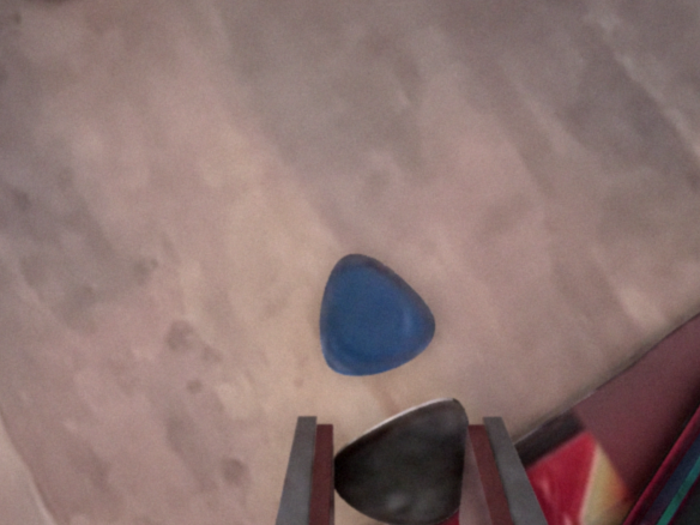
From the fingertips, the distance to the blue pry pick at (382, 338) comes to 5.0 cm.
